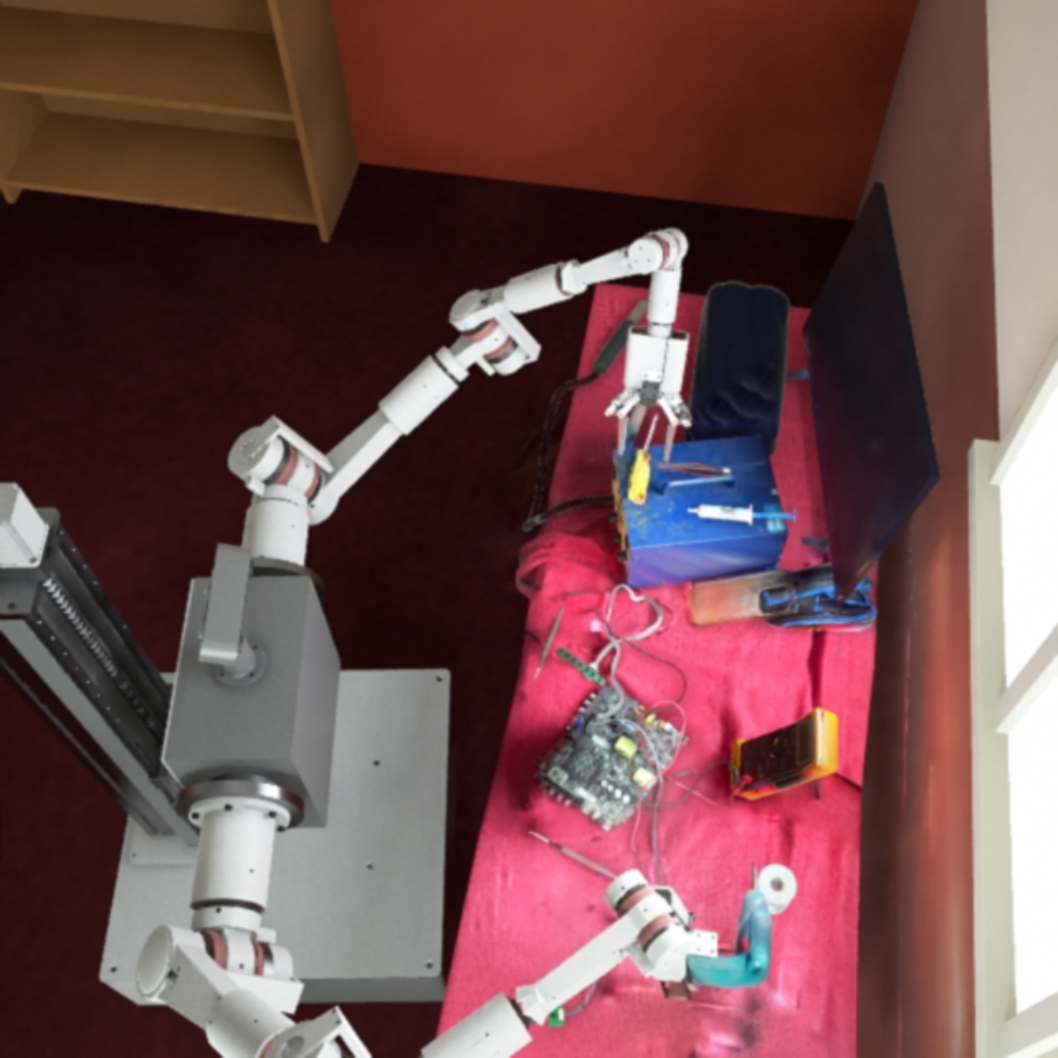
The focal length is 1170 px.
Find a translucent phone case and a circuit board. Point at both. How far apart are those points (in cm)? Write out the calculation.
Translucent phone case: pixel (743, 592), depth ≈ 186.2 cm
Circuit board: pixel (595, 792), depth ≈ 169.8 cm
Offset in the image plane ≈ 37.3 cm
Depth offset = 186.2 − 169.8 = 16.4 cm
Straight-line distance = √(offset in the image plane² + depth offset²) = √(37.3² + 16.4²) = 40.7 cm
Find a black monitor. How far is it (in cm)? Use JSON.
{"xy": [847, 334], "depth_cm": 185.7}
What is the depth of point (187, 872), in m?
2.008
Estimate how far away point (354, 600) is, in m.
2.740
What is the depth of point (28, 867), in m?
2.415
